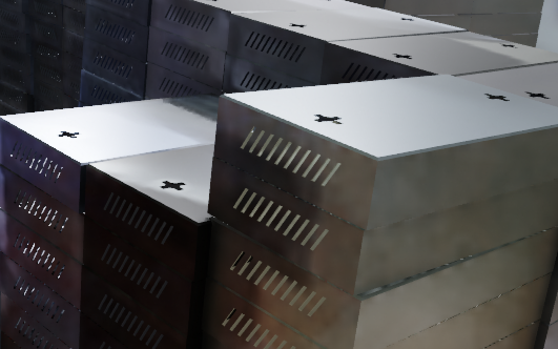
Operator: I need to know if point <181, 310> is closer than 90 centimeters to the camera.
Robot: Yes.
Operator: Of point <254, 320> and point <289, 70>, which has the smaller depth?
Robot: Point <254, 320>.
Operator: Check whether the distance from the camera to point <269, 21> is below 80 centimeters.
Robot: Yes.
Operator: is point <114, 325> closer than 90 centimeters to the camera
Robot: Yes.
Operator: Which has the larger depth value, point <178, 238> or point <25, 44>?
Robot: Point <25, 44>.
